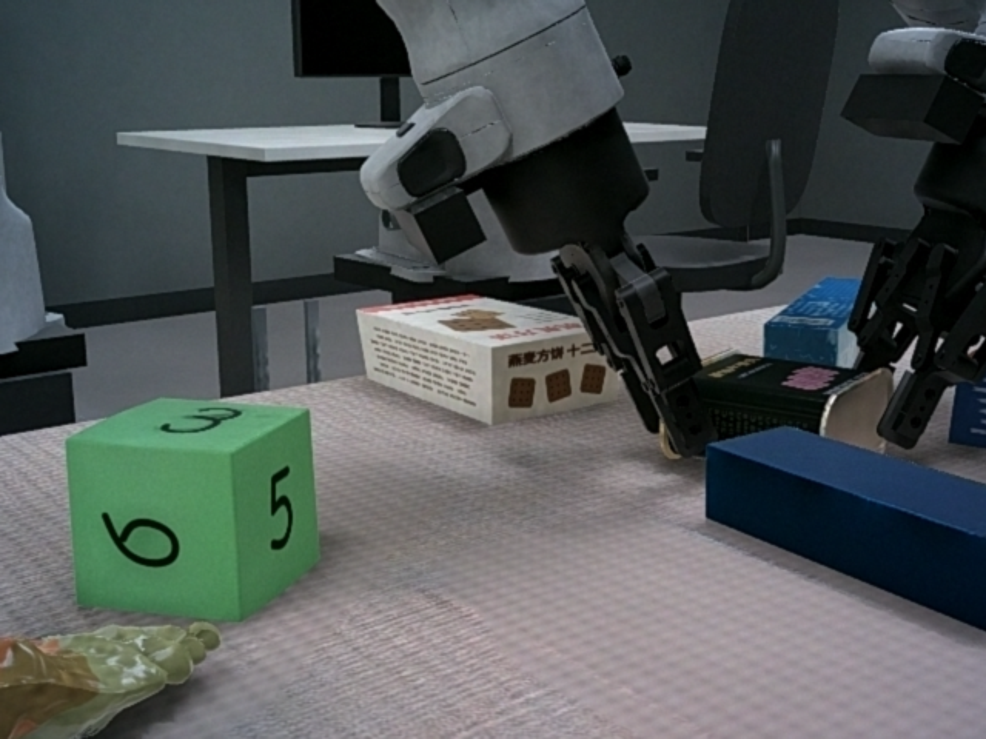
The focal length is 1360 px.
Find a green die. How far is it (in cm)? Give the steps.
Position in the image: (154, 535)
Edges: (71, 518), (315, 501)
Size in the image = sqrt((315 - 71)^2 + (518 - 501)^2) = 245 px
Actual size: about 9.4 cm
Depth = focal length * actual size / size in the image = 1360 * 9.4 / 245 = 52.2 cm
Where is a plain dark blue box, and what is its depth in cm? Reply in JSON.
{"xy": [959, 561], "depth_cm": 51.0}
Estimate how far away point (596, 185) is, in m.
0.63
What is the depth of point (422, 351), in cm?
82.9
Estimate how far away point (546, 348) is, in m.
0.80
